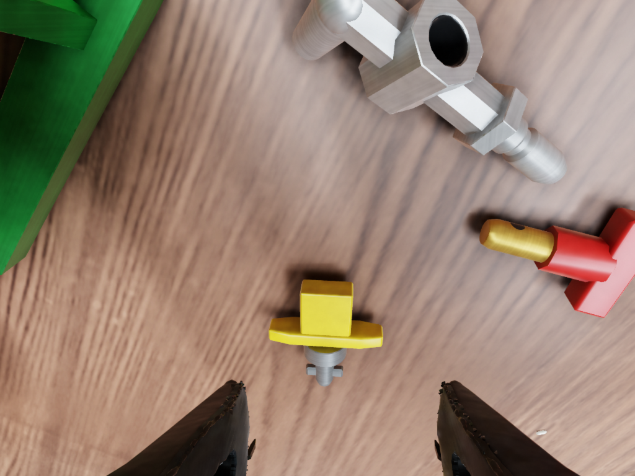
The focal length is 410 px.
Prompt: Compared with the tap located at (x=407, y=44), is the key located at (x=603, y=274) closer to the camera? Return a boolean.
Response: False

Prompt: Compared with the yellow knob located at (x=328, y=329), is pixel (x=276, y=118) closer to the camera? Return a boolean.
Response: True

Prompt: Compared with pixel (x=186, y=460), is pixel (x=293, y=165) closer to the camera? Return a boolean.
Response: False

